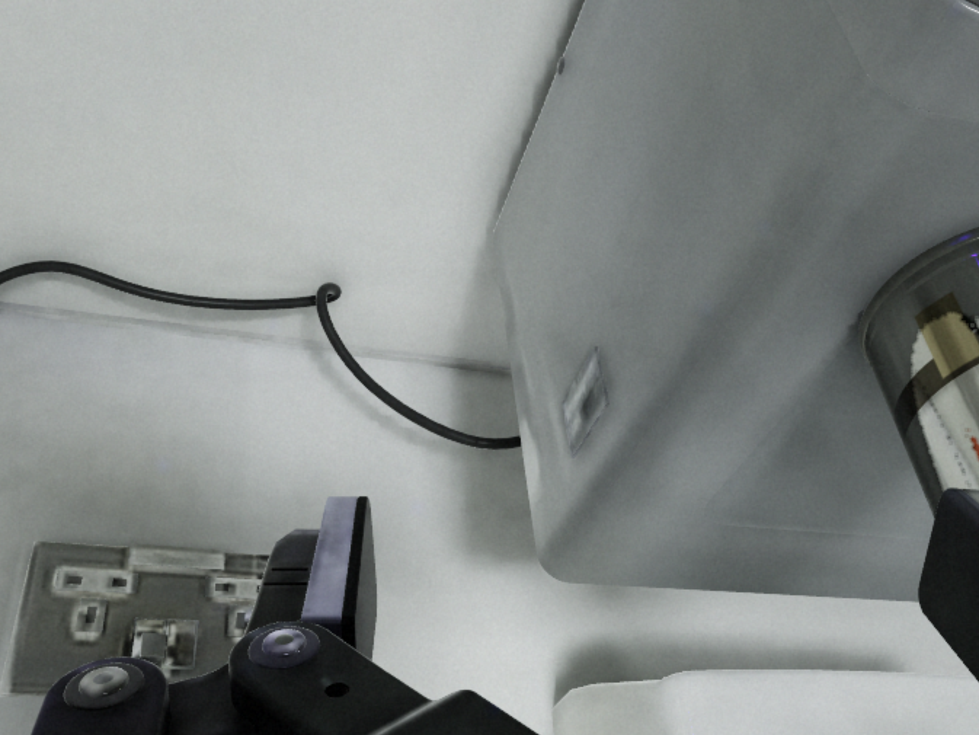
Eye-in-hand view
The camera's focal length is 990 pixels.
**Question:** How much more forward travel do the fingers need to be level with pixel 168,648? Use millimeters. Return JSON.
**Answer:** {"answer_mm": 291}

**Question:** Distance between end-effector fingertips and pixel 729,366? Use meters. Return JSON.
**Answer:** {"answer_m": 0.178}

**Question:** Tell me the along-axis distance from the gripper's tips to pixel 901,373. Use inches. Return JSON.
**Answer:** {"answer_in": 4.9}

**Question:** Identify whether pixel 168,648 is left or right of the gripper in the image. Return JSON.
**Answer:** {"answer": "left"}

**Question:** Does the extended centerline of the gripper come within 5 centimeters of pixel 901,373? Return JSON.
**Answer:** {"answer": false}

